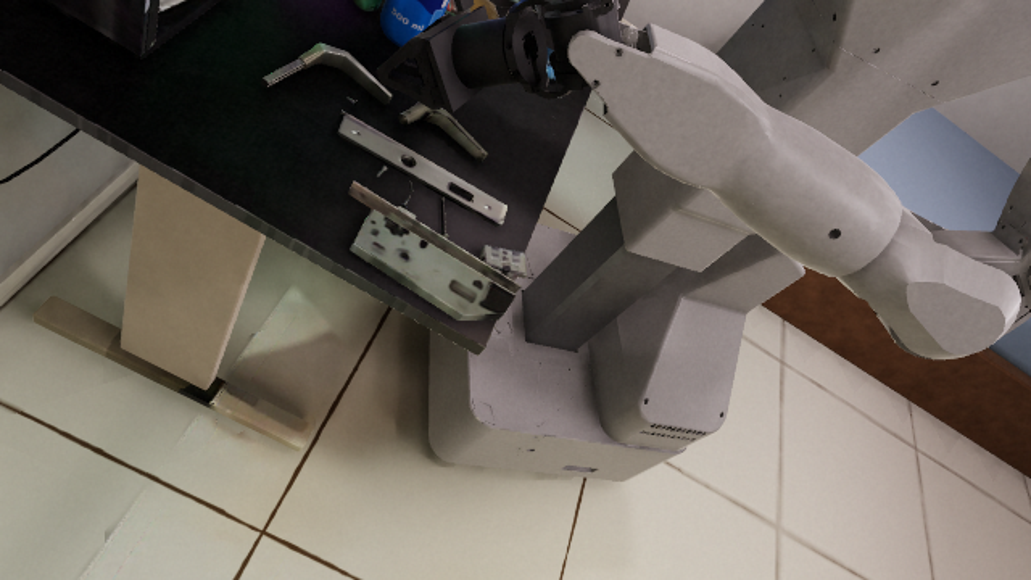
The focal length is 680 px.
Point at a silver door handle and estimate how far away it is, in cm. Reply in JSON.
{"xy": [348, 65], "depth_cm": 69.7}
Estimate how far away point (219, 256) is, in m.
0.90
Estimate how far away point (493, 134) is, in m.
0.77
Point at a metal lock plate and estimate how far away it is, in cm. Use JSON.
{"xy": [387, 144], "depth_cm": 67.3}
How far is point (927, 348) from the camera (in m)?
0.65
